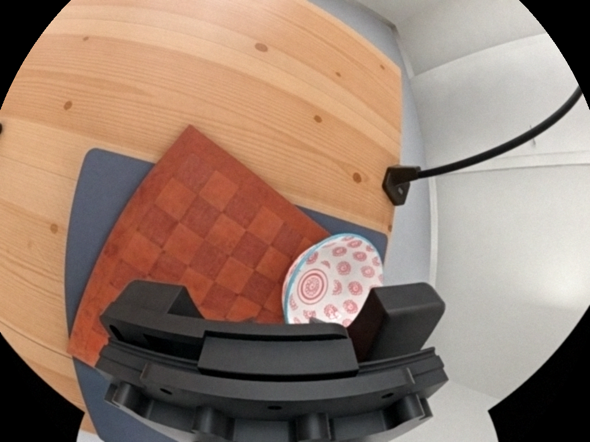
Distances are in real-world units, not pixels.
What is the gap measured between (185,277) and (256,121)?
17.3cm

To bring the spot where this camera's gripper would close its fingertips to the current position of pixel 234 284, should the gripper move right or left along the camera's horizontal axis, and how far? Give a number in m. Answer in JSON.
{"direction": "left", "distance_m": 0.050}

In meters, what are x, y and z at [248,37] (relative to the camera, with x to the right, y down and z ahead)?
(-0.058, -0.231, 0.199)

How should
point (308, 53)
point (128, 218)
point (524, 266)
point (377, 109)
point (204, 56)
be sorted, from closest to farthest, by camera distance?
point (128, 218)
point (204, 56)
point (308, 53)
point (377, 109)
point (524, 266)

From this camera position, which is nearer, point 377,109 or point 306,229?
point 306,229

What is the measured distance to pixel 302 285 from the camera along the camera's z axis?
22.4cm

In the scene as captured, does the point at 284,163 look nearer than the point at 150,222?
No

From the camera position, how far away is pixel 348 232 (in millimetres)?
270

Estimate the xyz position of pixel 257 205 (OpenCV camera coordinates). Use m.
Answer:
(-0.037, -0.015, 0.211)

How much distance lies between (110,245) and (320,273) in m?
0.214

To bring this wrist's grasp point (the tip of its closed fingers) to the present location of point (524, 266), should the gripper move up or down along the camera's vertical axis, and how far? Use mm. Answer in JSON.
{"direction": "down", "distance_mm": 262}

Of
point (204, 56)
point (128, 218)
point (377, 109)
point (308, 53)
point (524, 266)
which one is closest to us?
point (128, 218)

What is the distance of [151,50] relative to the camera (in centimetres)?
14.8

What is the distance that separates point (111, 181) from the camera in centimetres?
14.5

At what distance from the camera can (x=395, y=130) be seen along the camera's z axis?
0.323m

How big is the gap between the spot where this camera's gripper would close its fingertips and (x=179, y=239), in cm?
11.5

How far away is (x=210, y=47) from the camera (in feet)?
0.589

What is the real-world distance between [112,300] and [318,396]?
0.214 m

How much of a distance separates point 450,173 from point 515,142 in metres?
1.743

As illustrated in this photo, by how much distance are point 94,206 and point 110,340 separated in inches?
6.92

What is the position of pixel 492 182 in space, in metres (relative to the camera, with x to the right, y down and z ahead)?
(1.521, -0.300, 1.165)

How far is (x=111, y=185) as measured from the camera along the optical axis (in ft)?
0.476

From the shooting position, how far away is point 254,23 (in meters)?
0.201

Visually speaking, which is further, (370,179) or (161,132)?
(370,179)

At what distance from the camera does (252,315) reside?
0.211 meters

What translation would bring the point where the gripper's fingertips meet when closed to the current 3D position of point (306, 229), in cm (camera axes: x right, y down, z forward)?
(2.2, -6.6, 8.8)

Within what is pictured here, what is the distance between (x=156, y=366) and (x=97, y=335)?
0.217m
